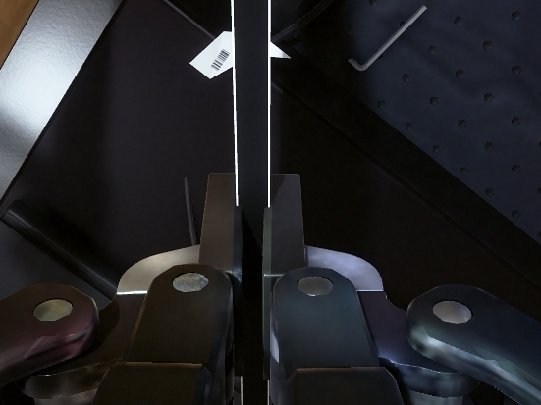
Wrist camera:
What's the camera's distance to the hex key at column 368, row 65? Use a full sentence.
From where the picture was taken, the hex key at column 368, row 65 is about 494 mm away.
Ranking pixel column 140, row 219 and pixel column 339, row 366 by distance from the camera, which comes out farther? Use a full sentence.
Of pixel column 140, row 219 and pixel column 339, row 366, the one farther from the camera is pixel column 140, row 219.
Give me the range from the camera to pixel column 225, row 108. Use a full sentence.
The distance from the camera to pixel column 225, row 108 is 453 mm.
